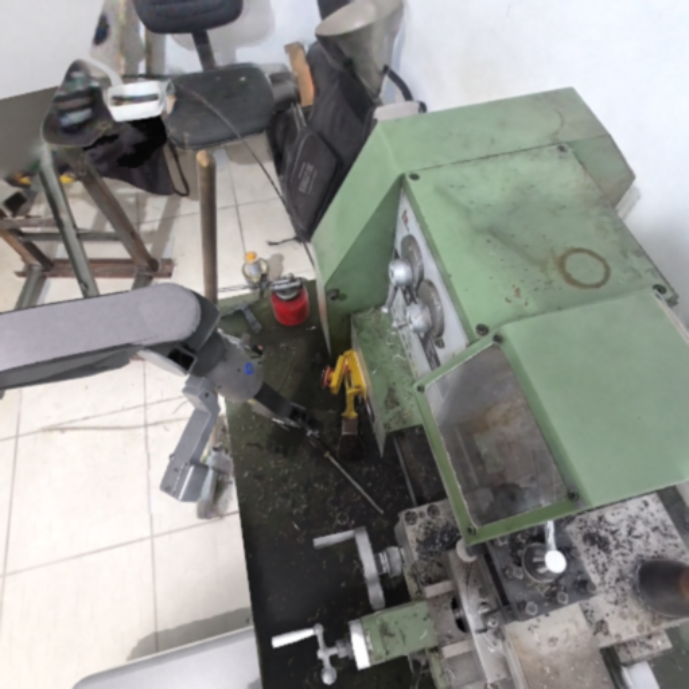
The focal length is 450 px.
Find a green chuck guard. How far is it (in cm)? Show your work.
Location: (625, 420)
Endpoints: (535, 316), (593, 508)
Size in the image = √((593 - 535)² + (508 - 316)²) = 201 px
Physical size ≈ 13.1 cm
Depth = focal length × physical size / size in the image = 450 × 13.1 / 201 = 29.3 cm
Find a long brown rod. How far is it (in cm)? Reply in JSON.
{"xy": [206, 159], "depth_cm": 44.4}
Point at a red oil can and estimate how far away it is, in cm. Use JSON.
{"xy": [291, 288], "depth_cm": 74.9}
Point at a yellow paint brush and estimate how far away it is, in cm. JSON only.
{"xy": [351, 450], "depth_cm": 69.9}
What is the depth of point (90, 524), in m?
1.409
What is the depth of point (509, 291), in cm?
37.1
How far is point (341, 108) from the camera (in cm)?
139.9
